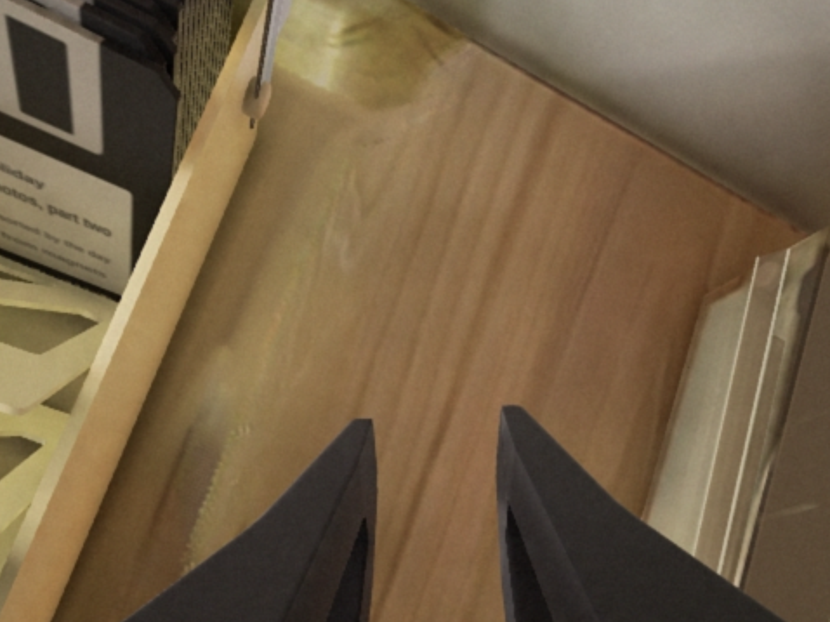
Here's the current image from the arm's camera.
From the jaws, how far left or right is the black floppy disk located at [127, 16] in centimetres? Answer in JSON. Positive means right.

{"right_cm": -7}

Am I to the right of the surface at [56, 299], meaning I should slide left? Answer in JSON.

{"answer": true}

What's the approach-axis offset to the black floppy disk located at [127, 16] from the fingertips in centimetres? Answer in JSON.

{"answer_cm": 9}

